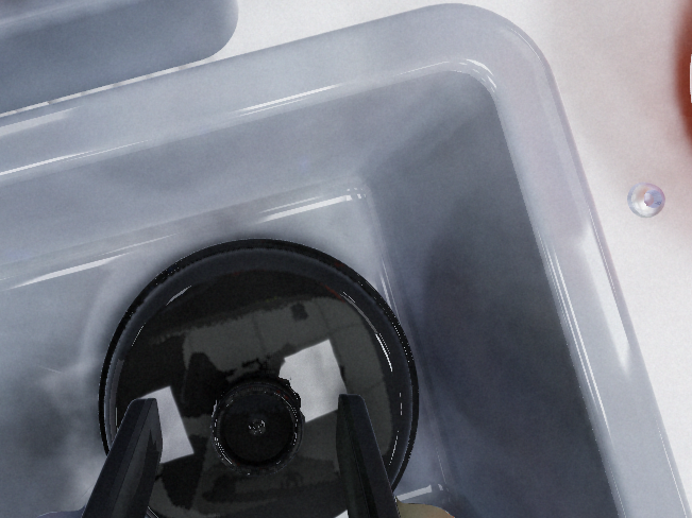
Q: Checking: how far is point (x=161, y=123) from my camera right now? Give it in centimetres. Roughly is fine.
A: 7
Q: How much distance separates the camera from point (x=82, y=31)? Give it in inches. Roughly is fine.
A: 2
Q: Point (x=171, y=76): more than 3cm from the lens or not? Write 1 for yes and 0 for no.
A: 1
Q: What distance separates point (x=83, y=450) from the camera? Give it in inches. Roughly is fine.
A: 5
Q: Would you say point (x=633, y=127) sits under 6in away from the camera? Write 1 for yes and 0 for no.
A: 1
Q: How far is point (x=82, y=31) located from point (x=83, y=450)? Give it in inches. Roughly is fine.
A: 6
